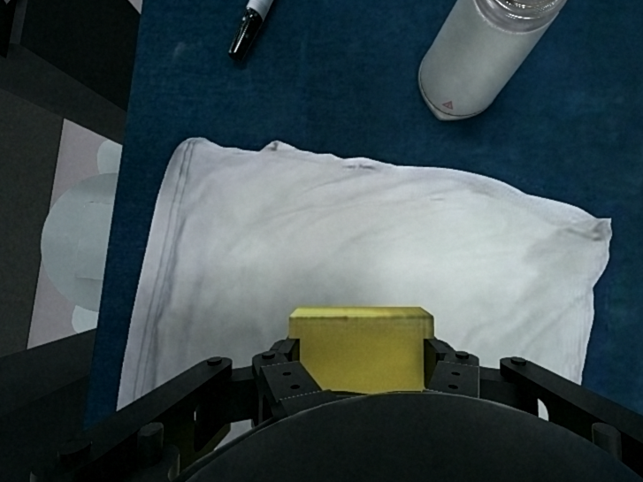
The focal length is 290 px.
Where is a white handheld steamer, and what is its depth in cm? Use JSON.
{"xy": [486, 19], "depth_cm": 17.3}
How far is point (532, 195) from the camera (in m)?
0.259
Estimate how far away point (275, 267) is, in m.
0.254
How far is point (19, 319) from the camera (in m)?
0.957
